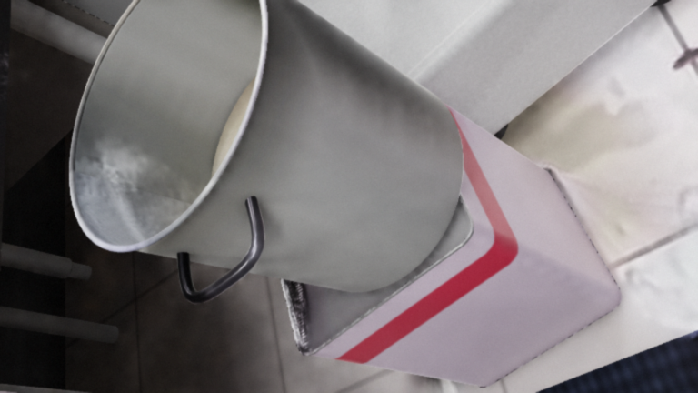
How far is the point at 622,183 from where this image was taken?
0.998m

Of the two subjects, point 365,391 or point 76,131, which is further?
point 365,391

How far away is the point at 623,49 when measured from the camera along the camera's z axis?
1.049 meters

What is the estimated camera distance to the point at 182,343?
1517 mm

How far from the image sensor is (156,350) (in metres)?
1.567

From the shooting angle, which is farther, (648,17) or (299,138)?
(648,17)

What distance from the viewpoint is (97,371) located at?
1.692m

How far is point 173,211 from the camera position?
2.414 ft

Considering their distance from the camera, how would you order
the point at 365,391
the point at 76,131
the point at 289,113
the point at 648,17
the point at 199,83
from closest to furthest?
the point at 289,113
the point at 76,131
the point at 199,83
the point at 648,17
the point at 365,391

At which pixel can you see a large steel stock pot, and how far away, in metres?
(172,105), 0.760 metres

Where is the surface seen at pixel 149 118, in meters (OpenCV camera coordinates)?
(-0.199, -0.077, 0.747)

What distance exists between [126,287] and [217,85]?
3.448 feet

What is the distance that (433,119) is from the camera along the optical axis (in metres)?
0.702

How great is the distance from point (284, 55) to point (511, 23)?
1.474 feet

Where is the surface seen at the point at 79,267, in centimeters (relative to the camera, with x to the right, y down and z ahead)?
(-65.0, 17.2, 181.0)

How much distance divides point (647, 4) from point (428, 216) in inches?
19.41

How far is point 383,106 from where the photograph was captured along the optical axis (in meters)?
0.638

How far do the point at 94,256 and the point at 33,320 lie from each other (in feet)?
1.075
